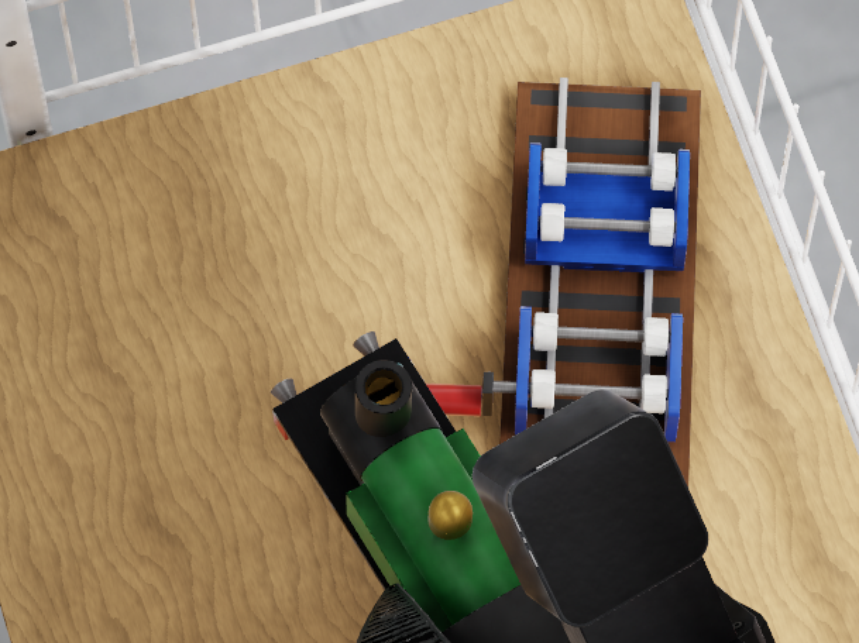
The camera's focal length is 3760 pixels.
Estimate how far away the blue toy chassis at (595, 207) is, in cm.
130.8
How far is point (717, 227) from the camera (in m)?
1.343
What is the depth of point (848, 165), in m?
2.373
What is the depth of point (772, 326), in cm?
133.0
